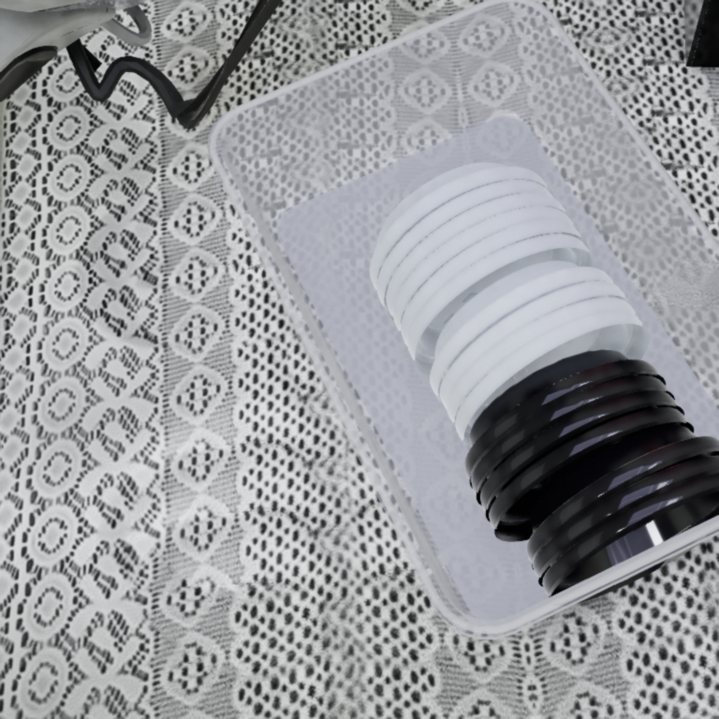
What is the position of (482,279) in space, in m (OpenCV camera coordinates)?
(0.049, -0.032, 0.467)

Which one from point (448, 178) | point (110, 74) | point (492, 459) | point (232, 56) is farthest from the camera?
point (448, 178)

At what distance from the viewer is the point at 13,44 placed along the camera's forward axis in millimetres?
346

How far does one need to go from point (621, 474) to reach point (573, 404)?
29mm

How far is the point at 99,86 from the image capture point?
0.381 m

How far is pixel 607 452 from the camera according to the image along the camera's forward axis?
40.3 centimetres

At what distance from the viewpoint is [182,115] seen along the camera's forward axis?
0.376 meters

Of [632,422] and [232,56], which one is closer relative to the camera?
[232,56]

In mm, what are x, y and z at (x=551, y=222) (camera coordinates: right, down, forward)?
(73, -52, 446)

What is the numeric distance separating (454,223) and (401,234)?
0.075ft

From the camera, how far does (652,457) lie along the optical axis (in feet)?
1.291

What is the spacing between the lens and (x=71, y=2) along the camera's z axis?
0.322 metres

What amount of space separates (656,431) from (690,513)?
2.27 inches

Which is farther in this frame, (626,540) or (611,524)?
(626,540)

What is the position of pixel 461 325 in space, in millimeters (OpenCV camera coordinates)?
(38, -13, 439)

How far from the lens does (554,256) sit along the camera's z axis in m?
0.482

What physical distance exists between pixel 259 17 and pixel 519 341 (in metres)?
0.149

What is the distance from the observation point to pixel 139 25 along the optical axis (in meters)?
0.384

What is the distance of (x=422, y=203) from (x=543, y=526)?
132 mm

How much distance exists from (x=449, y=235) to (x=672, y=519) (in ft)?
0.459

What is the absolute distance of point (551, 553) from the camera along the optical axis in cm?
40.5

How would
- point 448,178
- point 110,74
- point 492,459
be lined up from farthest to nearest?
point 448,178 > point 492,459 > point 110,74
